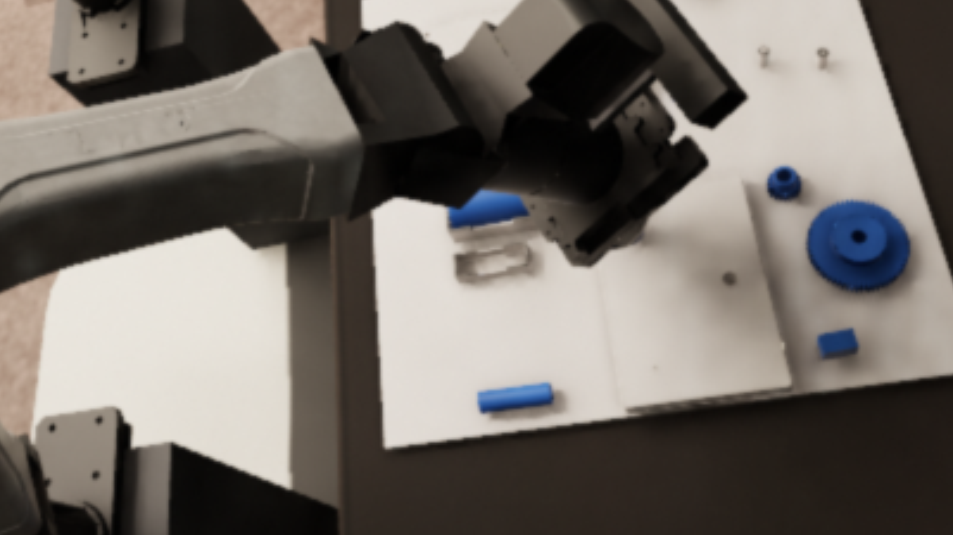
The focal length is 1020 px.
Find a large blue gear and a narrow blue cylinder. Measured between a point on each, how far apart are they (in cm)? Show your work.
Large blue gear: pixel (887, 248), depth ≈ 66.4 cm
Narrow blue cylinder: pixel (538, 395), depth ≈ 68.0 cm
Difference across the image ≈ 24.5 cm
Depth difference = 68.0 − 66.4 = 1.6 cm
Distance = √(difference across the image² + depth difference²) = √(24.5² + 1.6²) = 24.6 cm
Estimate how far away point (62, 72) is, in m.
0.964
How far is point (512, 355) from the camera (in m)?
0.712
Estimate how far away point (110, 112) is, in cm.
41.7
